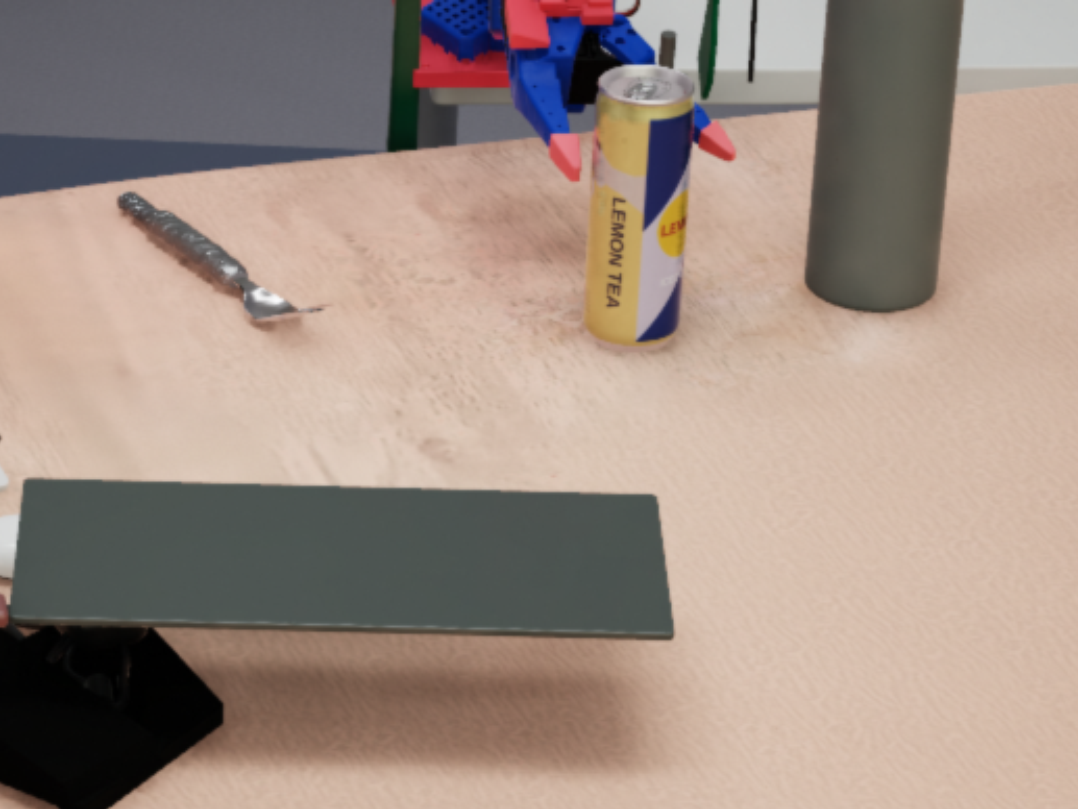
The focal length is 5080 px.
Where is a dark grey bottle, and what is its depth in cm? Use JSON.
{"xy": [860, 226], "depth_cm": 274.3}
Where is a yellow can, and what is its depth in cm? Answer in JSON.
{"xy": [655, 203], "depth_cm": 266.6}
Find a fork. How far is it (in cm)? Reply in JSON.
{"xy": [172, 228], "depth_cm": 280.0}
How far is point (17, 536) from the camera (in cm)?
234.7
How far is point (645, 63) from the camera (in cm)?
272.1
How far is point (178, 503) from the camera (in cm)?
238.2
